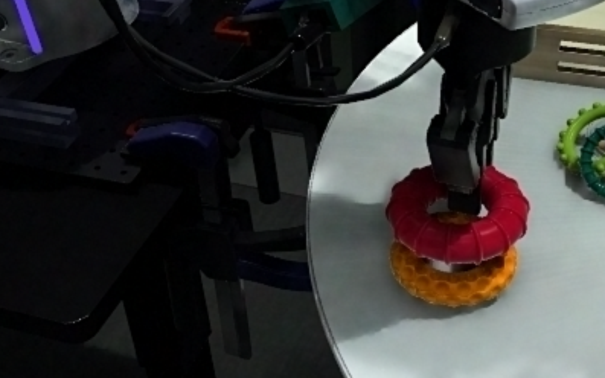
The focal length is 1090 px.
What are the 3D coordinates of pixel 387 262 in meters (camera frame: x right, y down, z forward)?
(0.061, 0.053, 0.787)

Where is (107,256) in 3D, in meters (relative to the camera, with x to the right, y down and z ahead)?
(-0.151, 0.052, 0.839)

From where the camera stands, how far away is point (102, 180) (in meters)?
0.90

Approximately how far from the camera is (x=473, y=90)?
674 millimetres

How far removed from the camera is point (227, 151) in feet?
2.97

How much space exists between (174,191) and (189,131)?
0.179 ft

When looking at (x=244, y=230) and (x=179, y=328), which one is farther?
(x=179, y=328)

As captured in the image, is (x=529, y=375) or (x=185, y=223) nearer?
(x=529, y=375)

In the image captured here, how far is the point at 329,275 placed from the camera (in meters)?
0.78

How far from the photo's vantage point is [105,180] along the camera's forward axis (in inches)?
35.32

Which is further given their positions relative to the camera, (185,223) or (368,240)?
(185,223)

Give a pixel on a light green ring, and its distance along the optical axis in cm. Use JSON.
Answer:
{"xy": [567, 136], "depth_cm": 86.6}

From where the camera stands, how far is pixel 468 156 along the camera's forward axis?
674 millimetres

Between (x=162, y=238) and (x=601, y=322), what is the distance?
34.7 cm

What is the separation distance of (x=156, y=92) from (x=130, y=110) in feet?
0.11

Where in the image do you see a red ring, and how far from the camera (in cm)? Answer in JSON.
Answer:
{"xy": [404, 197], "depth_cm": 73.7}

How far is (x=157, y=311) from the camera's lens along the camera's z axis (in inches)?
46.41

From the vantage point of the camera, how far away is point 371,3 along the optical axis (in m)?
0.65

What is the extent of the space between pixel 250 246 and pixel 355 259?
0.527 ft

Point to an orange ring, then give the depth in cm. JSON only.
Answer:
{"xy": [450, 288], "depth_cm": 73.3}
